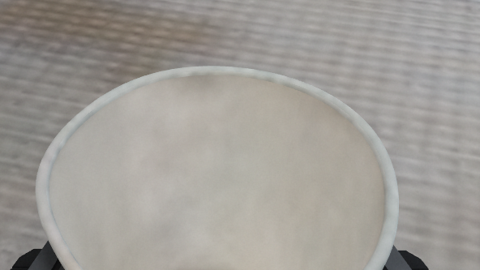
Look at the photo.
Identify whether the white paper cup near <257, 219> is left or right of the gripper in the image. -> right
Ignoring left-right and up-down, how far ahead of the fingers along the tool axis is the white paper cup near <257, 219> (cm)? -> ~2.7 cm
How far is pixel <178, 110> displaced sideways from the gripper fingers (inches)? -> left 0.4 in
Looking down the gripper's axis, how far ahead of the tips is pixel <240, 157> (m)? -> ~0.020 m
